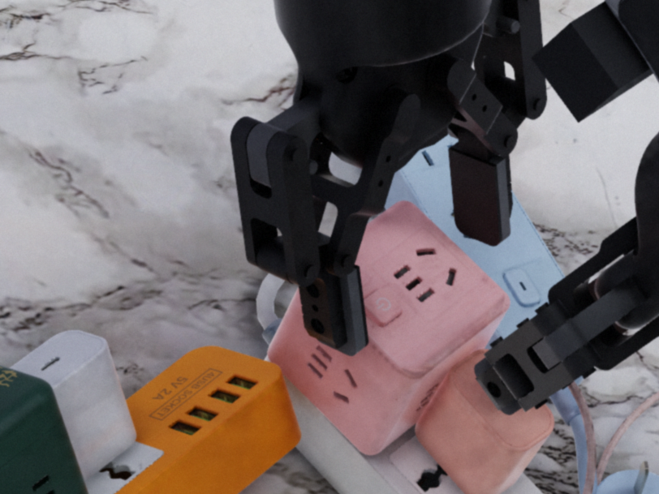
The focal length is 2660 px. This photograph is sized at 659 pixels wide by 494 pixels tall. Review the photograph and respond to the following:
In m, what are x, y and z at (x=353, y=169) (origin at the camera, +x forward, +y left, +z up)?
(1.128, -0.010, 0.033)

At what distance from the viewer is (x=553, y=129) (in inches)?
46.15

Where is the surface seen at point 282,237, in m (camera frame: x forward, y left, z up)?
(0.926, 0.017, 0.003)

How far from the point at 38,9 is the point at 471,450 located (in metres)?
0.28

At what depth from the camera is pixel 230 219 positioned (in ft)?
3.60

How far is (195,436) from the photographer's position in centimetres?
97.2

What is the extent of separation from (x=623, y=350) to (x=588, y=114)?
102 mm

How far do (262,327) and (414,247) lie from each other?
0.10 m

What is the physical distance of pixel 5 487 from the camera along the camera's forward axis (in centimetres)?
90.4

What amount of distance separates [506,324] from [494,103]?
13.2 cm

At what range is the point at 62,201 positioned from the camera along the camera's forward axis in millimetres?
1077

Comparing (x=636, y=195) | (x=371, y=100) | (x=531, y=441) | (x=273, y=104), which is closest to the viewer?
(x=636, y=195)

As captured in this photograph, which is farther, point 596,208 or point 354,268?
point 596,208

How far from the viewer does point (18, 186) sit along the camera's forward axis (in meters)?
1.07

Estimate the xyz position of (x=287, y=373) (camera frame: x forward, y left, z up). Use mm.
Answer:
(1020, 16, -48)

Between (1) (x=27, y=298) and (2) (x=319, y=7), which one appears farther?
(1) (x=27, y=298)

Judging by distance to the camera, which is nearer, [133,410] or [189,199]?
[133,410]

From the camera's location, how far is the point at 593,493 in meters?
1.06

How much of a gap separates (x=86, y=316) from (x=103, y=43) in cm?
13.7

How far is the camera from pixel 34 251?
41.73 inches

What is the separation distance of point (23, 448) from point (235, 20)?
0.31m

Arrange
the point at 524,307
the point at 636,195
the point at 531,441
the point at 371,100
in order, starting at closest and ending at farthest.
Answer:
the point at 636,195 → the point at 371,100 → the point at 531,441 → the point at 524,307

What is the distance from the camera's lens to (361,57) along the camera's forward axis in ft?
2.91
